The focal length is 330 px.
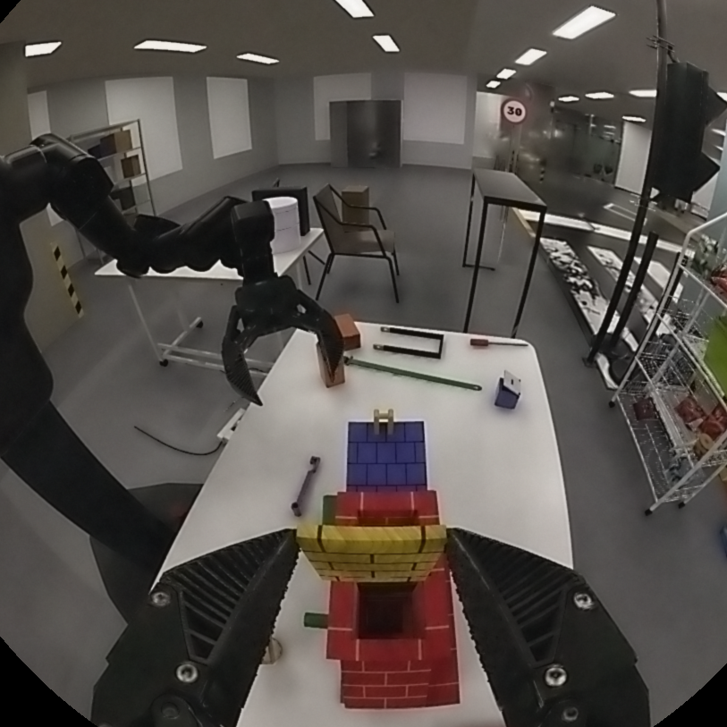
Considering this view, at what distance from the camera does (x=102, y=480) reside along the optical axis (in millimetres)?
555

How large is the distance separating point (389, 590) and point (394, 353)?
560 millimetres

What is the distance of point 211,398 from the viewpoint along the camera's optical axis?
1705 mm

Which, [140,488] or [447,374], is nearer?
[447,374]

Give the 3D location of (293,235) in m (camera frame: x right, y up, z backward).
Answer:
(-0.306, 0.546, -1.345)

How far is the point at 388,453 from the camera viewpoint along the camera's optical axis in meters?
0.341

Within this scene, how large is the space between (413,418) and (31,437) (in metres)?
0.726

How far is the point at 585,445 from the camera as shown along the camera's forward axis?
138.2 centimetres

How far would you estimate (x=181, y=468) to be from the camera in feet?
4.481

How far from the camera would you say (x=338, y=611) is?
0.167 meters

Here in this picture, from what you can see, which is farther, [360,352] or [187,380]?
[187,380]

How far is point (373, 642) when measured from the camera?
0.151 m

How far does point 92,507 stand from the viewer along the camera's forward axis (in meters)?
0.519

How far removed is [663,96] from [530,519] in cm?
188.7

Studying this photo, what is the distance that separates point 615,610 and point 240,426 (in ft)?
4.807

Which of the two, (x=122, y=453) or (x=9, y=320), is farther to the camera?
(x=122, y=453)

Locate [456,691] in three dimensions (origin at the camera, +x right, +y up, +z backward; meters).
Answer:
(0.084, -0.326, -0.206)

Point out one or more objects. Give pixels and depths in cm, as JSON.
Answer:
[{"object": "wire cart", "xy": [641, 349], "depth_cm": 125.5}, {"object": "yellow divider wall", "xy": [359, 551], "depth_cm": 11.2}]
